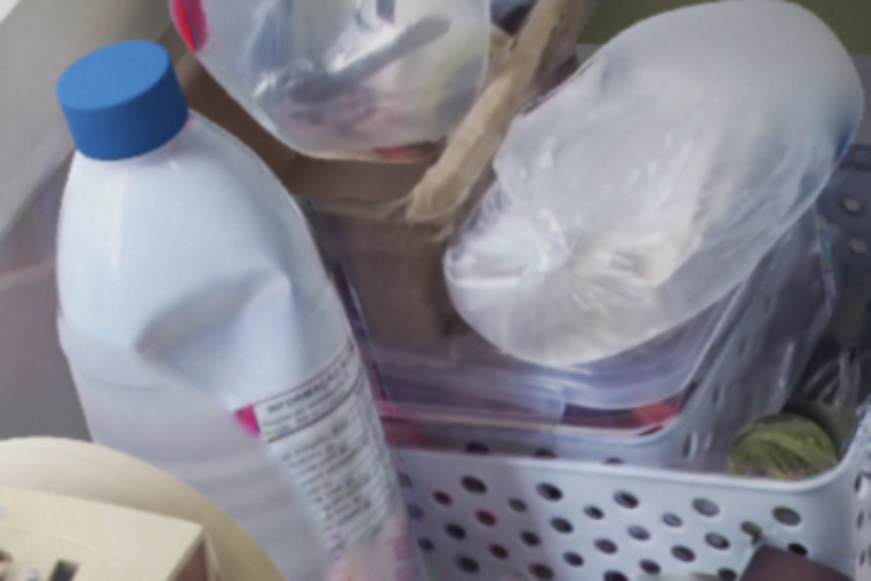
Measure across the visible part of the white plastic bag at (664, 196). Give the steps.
Physical span: about 8.5 cm
Endpoints: (570, 77), (734, 285)
Span in the image = sqrt((734 - 570)^2 + (285 - 77)^2) = 265 px
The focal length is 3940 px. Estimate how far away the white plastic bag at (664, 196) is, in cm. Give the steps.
Distance from the camera = focal length * physical span / span in the image = 3940 * 8.5 / 265 = 126.4 cm
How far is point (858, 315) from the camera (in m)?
1.306
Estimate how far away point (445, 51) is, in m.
1.240
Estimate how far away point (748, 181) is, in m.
1.187
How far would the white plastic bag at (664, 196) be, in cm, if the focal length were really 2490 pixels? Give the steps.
Distance from the camera = focal length * physical span / span in the image = 2490 * 8.5 / 265 = 79.9 cm
